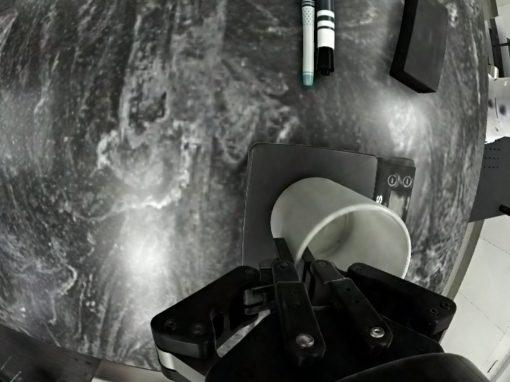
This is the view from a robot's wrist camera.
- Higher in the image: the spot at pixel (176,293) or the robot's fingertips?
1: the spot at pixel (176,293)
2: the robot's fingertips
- 2
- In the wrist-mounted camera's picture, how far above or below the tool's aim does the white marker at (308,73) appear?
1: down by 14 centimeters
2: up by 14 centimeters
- 2
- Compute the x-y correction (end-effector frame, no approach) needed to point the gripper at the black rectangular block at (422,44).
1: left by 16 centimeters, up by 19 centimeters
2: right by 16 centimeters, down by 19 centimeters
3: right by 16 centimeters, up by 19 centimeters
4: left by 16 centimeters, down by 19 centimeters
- 3
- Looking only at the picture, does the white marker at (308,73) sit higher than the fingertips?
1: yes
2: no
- 1
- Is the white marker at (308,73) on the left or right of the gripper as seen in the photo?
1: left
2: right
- 2
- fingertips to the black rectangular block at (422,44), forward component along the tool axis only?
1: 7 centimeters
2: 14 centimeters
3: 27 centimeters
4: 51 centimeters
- 1
